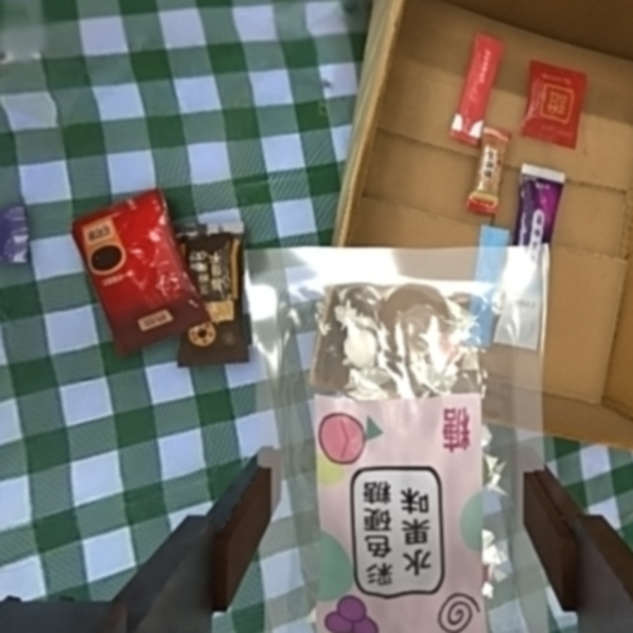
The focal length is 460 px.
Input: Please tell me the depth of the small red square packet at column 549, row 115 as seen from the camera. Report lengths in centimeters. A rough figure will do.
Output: Approximately 34 centimeters.
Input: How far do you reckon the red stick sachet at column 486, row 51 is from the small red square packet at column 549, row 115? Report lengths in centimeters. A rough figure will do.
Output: I get 8 centimeters.
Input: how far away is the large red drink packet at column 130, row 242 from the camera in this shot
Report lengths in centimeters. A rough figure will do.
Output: It's 36 centimeters away.
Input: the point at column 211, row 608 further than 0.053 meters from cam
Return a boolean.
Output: True
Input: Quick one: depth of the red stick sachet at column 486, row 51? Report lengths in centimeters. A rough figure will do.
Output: The red stick sachet at column 486, row 51 sits about 33 centimeters away.
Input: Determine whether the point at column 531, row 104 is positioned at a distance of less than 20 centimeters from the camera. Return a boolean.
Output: False
